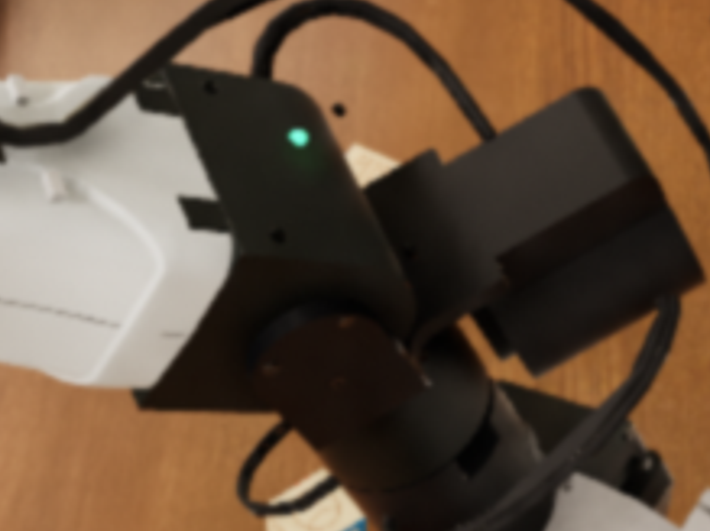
(1) How far off is the surface at x=322, y=270 from whoever took this picture? No need to be exact.
Solution: About 17 inches.
(2) How far off is the surface at x=656, y=325 from whoever took this picture? No need to be exact.
Solution: About 20 inches.
(3) How far off is the surface at x=578, y=76 from whoever took this picture? No need to be exact.
Solution: About 38 inches.
